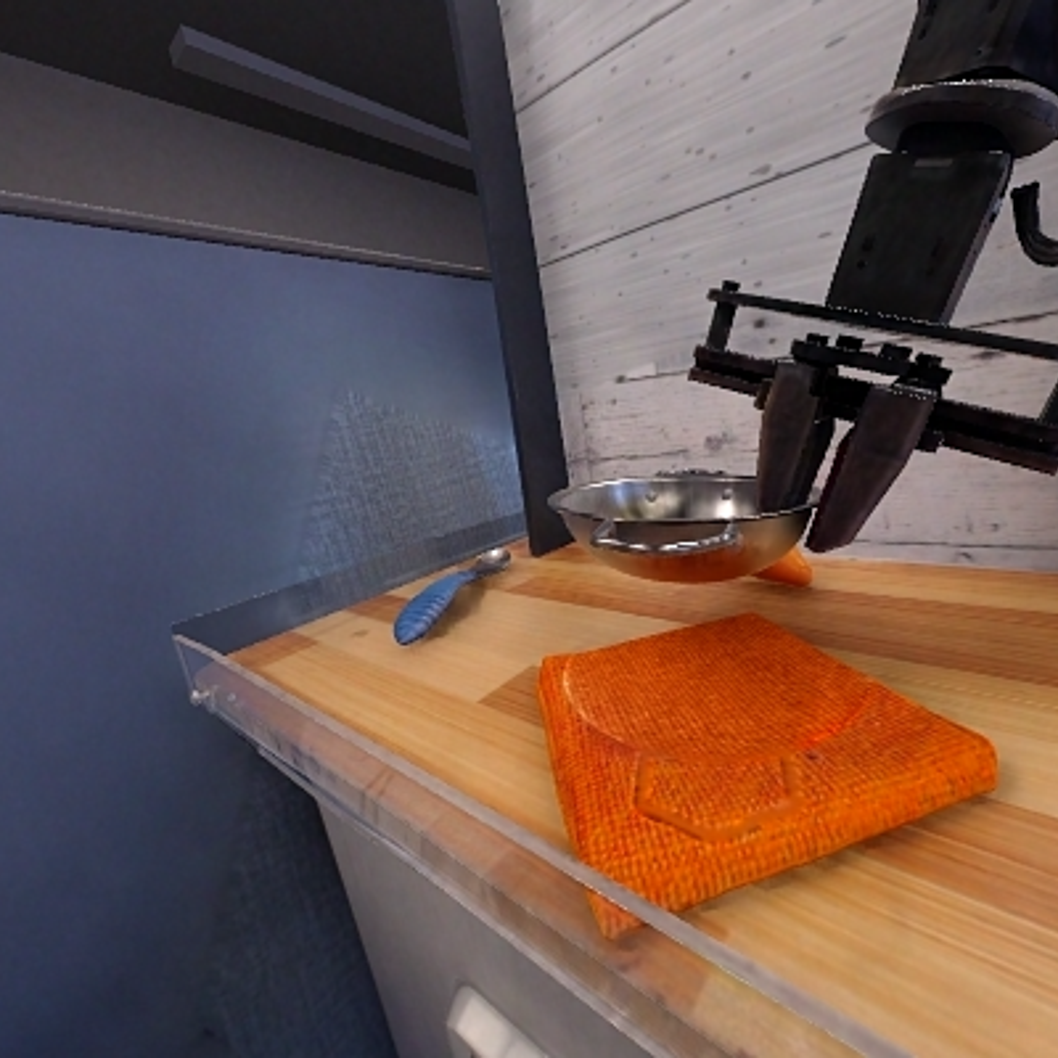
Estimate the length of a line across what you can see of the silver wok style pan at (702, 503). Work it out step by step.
Physical span ≈ 7.5 cm
Edges: (566, 526), (806, 526)
Span in pixels = 806 - 566 = 240 px
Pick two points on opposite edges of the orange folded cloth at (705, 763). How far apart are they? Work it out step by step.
Physical span ≈ 10.4 cm
Edges: (558, 796), (933, 714)
Span in pixels = √((933 - 558)² + (796 - 714)²) = 384 px
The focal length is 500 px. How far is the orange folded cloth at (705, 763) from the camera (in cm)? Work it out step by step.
Distance = focal length × physical span / span in pixels = 500 × 10.4 / 384 = 13.5 cm
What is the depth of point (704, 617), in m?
0.240
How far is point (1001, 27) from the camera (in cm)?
9.8
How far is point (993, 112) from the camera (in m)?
0.104
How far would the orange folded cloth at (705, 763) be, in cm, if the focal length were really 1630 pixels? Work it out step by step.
Distance = focal length × physical span / span in pixels = 1630 × 10.4 / 384 = 44.1 cm
